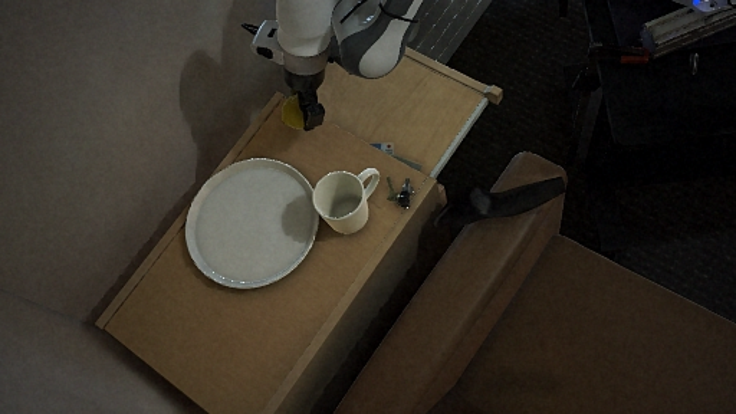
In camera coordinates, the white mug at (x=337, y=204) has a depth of 4 ft.
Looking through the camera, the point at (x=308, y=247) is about 4 ft away.
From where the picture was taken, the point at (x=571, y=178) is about 7 ft away.
